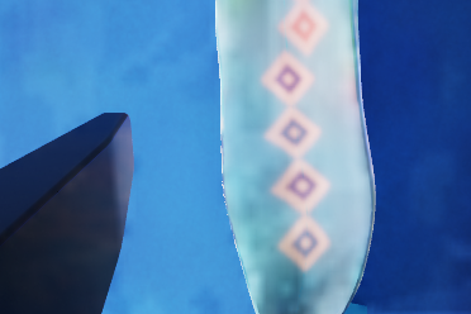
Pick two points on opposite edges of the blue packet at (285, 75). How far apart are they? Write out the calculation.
Physical span ≈ 3.0 cm
Opposite edges: (220, 78), (360, 73)
Span in the image = √((360 − 220)² + (78 − 73)²) = 140 px
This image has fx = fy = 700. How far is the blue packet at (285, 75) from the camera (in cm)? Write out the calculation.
Depth = focal length × physical span ÷ span in the image = 700 × 3.0 ÷ 140 = 15.0 cm
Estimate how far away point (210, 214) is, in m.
0.227
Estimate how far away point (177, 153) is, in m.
0.227
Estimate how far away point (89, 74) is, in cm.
22.5
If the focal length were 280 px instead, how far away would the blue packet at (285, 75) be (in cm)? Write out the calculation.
Depth = focal length × physical span ÷ span in the image = 280 × 3.0 ÷ 140 = 6.0 cm
